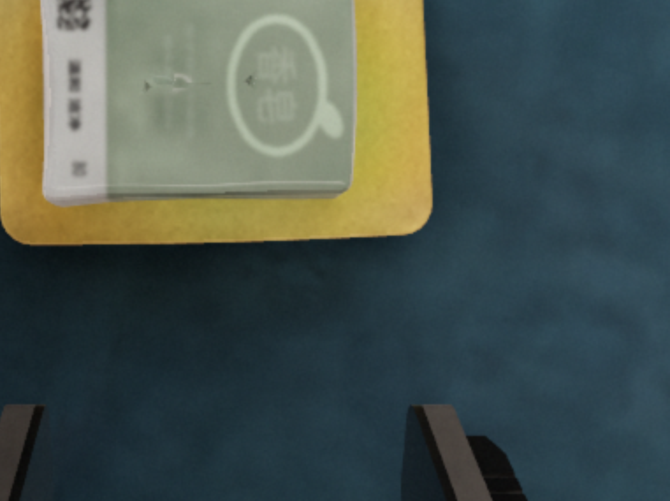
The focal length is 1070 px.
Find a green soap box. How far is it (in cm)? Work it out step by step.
Location: (213, 85)
Edges: (44, 89), (356, 84)
Apparent span = √((356 − 44)² + (89 − 84)²) = 312 px
Actual span ≈ 7.2 cm
Depth = focal length × actual span ÷ apparent span = 1070 × 7.2 ÷ 312 = 24.7 cm
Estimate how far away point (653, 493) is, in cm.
29.3
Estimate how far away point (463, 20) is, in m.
0.298
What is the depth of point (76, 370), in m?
0.293
